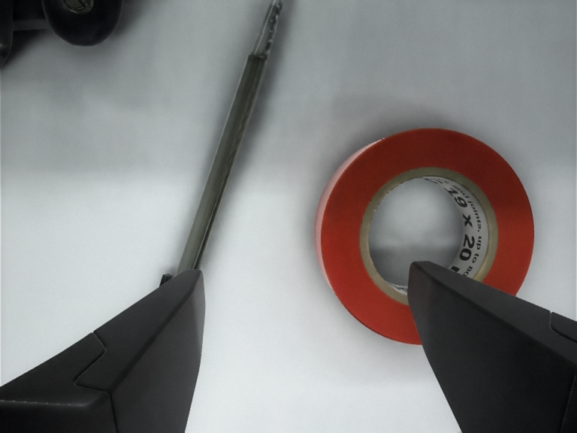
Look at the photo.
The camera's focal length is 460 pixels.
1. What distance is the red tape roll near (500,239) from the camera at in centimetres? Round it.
Its depth is about 14cm.
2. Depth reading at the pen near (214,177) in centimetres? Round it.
Roughly 15cm.
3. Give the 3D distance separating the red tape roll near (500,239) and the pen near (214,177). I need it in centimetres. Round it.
About 9cm, straight-line.
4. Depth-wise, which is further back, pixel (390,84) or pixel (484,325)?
Pixel (390,84) is further away.
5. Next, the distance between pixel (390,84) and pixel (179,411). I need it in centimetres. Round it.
Best guess: 12cm.
